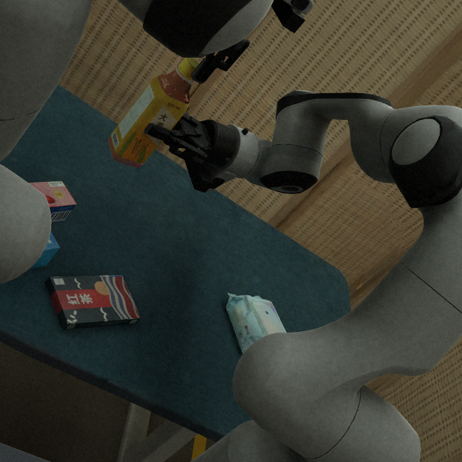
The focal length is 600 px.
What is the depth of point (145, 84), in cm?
193.8
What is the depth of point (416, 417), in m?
1.771
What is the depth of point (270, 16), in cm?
178.4
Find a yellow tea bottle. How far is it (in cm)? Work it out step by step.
Position in the image: (130, 133)
Opposite edges: (133, 103), (167, 129)
Size in the image = √((167 − 133)² + (129 − 103)²) = 43 px
Real size ≈ 6.8 cm
Depth = focal length × real size / size in the image = 600 × 6.8 / 43 = 94.9 cm
